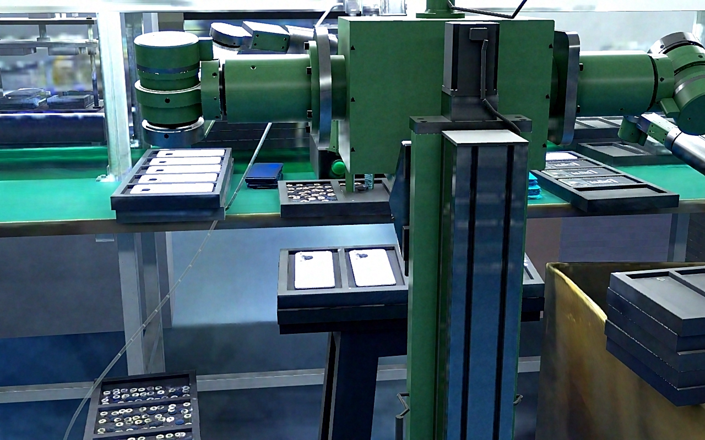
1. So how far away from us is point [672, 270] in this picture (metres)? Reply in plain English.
Point [672, 270] is at a depth of 1.4 meters.
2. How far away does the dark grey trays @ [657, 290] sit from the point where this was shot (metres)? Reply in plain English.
The dark grey trays @ [657, 290] is at a depth of 1.3 meters.
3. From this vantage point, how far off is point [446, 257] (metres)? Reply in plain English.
In camera coordinates, point [446, 257] has a depth of 1.0 meters.
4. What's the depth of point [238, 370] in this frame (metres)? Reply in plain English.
The distance from the camera to point [238, 370] is 2.7 meters.
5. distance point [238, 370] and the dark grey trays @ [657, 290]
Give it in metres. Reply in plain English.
Going straight from point [238, 370] to the dark grey trays @ [657, 290] covers 1.7 meters.
